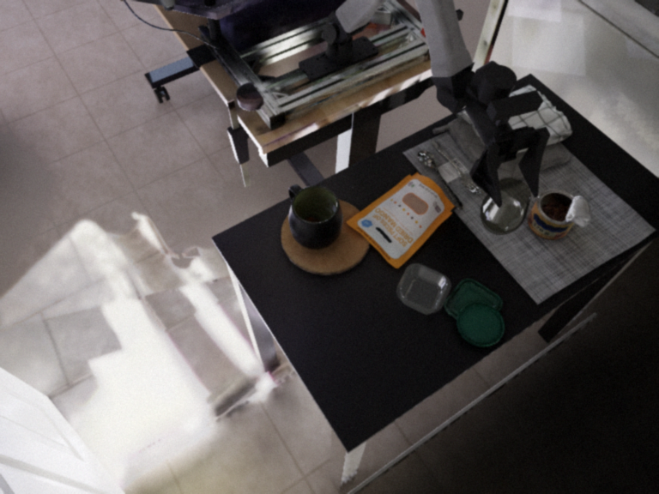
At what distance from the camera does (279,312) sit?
1.01 meters

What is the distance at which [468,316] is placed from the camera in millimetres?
993

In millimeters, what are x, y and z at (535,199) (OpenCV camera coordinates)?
(442, -102, 1145)

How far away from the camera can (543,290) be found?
103.2 cm

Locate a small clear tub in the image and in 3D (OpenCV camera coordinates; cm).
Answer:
[414,287], at (16.3, 7.9, 103.4)

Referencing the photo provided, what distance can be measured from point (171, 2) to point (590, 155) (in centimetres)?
93.6

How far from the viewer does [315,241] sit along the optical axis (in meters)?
1.00

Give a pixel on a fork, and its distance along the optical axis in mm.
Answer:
(464, 177), 1166 mm

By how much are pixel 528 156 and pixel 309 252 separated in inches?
17.86

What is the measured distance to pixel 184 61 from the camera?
7.503 feet

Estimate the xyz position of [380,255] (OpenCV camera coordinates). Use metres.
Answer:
(0.102, 0.016, 1.074)

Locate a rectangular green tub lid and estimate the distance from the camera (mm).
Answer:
(460, 297), 1022 mm

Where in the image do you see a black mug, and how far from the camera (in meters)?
(311, 206), 1.076 meters

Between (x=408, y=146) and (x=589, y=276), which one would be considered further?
(x=408, y=146)

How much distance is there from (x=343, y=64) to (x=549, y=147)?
0.52 m

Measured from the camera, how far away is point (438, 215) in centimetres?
109.5

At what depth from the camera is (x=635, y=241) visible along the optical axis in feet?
3.57

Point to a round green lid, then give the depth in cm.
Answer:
[477,320], 99.0 cm

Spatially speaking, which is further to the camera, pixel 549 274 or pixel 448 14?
pixel 549 274

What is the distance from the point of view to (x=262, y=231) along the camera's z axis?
1100 millimetres

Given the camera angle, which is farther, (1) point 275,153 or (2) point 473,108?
(1) point 275,153

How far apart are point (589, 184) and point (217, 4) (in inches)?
37.52

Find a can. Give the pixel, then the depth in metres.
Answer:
[547,226], 1.060 metres
